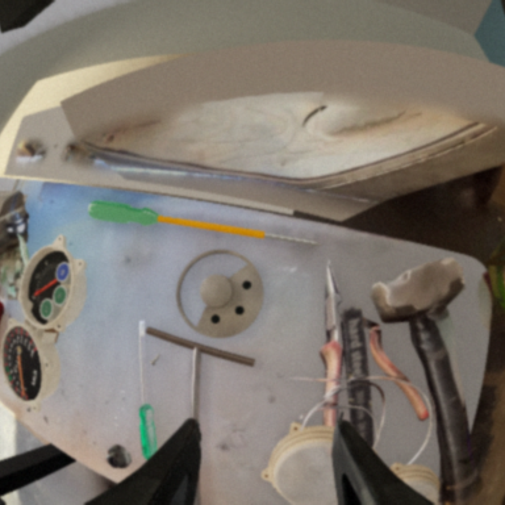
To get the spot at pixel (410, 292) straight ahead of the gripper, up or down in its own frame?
In the gripper's own frame, pointing straight at the spot at pixel (410, 292) requires the gripper to move down.

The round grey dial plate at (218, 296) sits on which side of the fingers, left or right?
It's left for the round grey dial plate at (218, 296).

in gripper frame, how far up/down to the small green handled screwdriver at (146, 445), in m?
For the arm to point straight at the small green handled screwdriver at (146, 445), its up/down shift in the tool frame is 0.153 m down.

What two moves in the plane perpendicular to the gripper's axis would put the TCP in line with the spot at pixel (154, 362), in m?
The sideways and vertical offset from the gripper's axis to the spot at pixel (154, 362) is 0.121 m left and 0.089 m down.

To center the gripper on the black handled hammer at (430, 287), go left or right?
Right, as far as I can tell.

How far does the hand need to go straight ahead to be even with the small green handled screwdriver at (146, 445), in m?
Around 0.078 m forward.

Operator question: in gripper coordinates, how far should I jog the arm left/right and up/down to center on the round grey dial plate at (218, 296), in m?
In gripper coordinates, pointing the fingers straight at the round grey dial plate at (218, 296) calls for a shift of 0.053 m left and 0.028 m down.

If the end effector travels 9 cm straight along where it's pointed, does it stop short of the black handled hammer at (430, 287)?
yes

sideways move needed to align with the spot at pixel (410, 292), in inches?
That's 4.8 in right.

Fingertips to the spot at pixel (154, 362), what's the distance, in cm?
approx 20.4 cm

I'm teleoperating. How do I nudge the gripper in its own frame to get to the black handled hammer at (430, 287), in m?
The TCP reaches the black handled hammer at (430, 287) after a tool-frame translation of 0.148 m right, 0.016 m down and 0.153 m forward.

